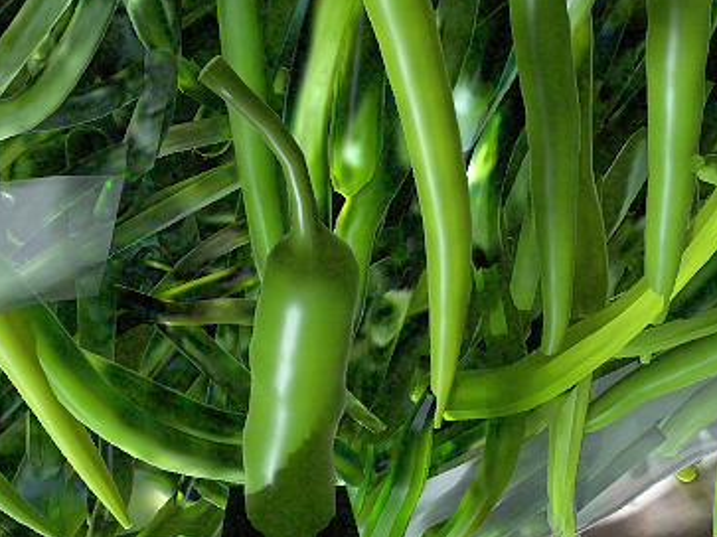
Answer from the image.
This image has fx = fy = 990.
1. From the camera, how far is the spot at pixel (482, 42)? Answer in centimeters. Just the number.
23
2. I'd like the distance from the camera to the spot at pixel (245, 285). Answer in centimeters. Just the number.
25
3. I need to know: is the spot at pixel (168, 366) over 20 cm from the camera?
yes
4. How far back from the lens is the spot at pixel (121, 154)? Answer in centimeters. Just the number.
22
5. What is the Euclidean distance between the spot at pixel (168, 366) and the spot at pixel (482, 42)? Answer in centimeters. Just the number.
14
